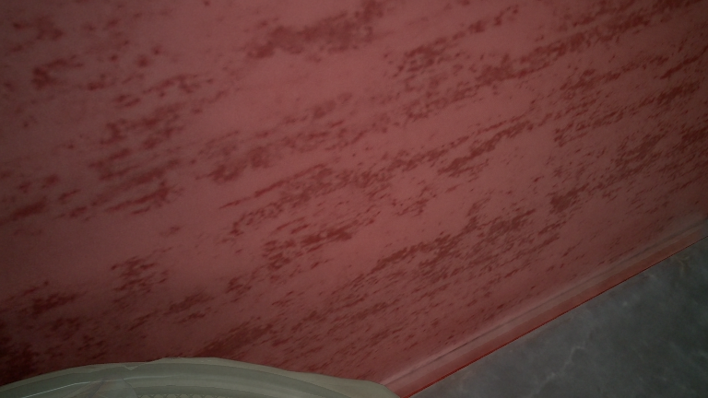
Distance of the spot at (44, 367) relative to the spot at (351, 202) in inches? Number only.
7.0
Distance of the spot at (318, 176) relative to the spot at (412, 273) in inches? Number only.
5.6
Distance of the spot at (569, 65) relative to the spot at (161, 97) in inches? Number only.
10.2
